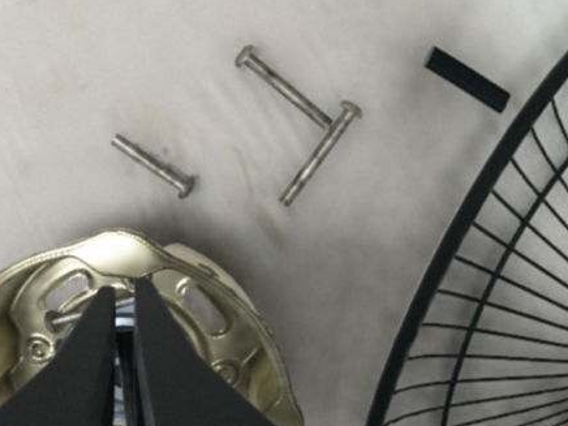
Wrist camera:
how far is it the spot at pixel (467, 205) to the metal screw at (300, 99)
It's about 2.1 inches.
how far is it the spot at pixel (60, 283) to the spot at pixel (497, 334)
It's about 5.5 inches.
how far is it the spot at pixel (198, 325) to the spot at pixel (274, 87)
It's about 2.9 inches.
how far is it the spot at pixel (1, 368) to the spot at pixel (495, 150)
It's about 5.9 inches.
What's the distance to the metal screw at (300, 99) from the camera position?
The camera is 6.1 inches from the metal screw at (300, 99).
